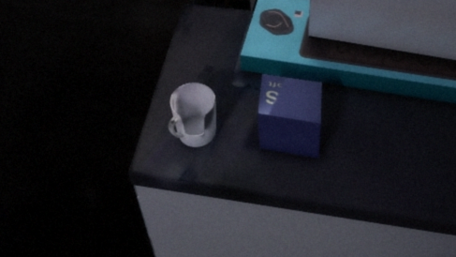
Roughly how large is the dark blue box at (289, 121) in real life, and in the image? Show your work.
Actual span ~ 12.0 cm
Edges: (286, 152), (294, 78)
Span in pixels = sqrt((294 - 286)**2 + (152 - 78)**2) = 74 px
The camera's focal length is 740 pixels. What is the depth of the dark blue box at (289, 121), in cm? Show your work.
Distance from the camera = focal length * actual span / span in pixels = 740 * 12.0 / 74 = 120.0 cm
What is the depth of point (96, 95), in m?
2.031
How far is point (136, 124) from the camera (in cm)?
196.4
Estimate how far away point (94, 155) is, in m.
1.917
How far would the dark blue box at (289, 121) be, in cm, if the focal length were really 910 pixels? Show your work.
Distance from the camera = focal length * actual span / span in pixels = 910 * 12.0 / 74 = 147.6 cm
